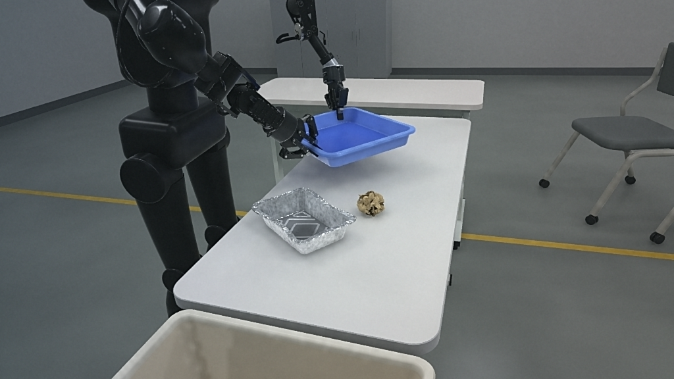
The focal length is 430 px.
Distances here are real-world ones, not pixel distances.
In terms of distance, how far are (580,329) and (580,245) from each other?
2.108ft

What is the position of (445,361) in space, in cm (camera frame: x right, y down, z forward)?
(39.7, 62.7, 157.7)

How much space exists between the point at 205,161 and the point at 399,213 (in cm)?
60.9

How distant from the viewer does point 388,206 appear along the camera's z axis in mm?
1071

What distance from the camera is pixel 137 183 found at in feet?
3.492

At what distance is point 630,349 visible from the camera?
5.188 feet

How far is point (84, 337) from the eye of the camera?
1785 mm

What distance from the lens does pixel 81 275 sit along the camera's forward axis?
2.182 metres

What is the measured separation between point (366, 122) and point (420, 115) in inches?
36.61

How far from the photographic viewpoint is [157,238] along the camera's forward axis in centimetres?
115.4

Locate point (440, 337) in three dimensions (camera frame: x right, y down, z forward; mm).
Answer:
(403, 577, 1681)

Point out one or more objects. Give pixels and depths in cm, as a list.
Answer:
- chair (599,128): 237.8 cm
- brown crumpled paper ball (372,206): 100.9 cm
- silver foil tray (318,227): 99.5 cm

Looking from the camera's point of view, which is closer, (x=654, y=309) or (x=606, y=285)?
(x=654, y=309)

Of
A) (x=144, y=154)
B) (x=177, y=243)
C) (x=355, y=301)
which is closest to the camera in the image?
(x=355, y=301)

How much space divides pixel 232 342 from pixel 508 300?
1.452 meters

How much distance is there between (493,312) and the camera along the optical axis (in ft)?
5.881

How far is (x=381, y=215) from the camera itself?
1.032 m

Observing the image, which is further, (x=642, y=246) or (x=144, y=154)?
(x=642, y=246)
